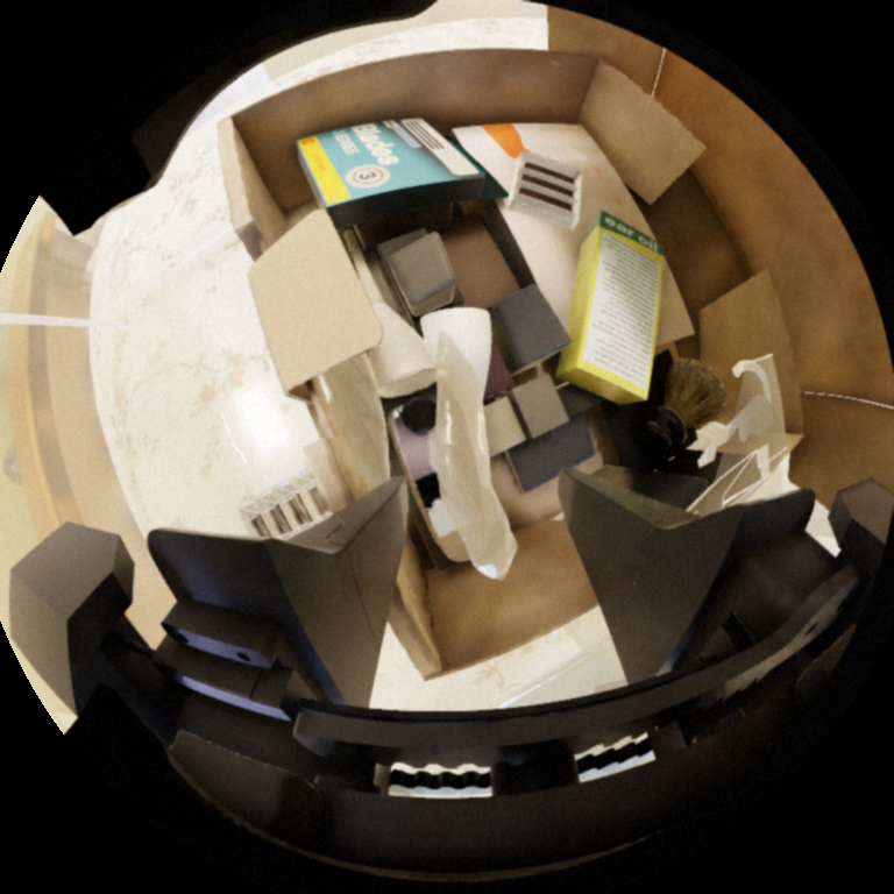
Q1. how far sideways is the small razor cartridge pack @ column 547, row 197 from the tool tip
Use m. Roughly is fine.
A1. right by 0.05

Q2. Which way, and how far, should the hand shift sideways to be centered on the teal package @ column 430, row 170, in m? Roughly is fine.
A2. left by 0.02

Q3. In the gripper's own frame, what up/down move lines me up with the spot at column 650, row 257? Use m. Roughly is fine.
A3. up by 0.10

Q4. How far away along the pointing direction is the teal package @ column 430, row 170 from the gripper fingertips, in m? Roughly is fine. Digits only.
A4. 0.07

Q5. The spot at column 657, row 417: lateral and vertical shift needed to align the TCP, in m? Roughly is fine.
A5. right by 0.11; up by 0.01

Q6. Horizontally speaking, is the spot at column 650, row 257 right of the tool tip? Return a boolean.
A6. true

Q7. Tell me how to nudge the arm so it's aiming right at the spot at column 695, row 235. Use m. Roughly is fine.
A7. right by 0.19; up by 0.15

